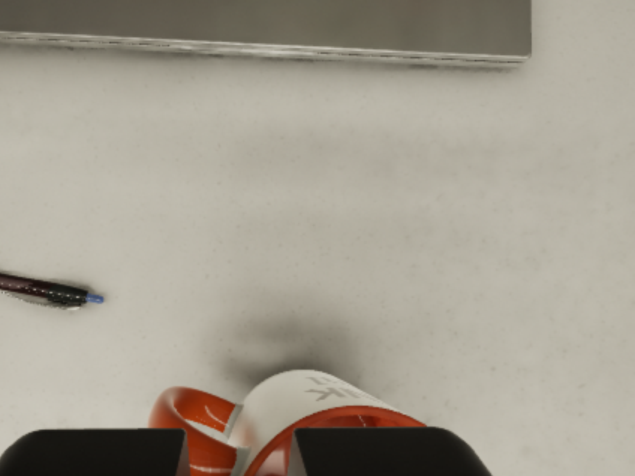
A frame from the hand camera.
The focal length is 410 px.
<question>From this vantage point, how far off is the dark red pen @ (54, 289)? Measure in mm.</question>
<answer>220</answer>
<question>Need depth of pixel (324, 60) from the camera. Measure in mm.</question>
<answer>289</answer>
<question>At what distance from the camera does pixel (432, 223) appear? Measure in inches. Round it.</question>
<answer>11</answer>
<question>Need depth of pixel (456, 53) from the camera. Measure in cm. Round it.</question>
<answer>28</answer>
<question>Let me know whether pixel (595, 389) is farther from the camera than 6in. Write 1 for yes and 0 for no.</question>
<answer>1</answer>
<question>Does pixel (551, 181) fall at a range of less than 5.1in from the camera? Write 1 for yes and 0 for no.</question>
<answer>0</answer>
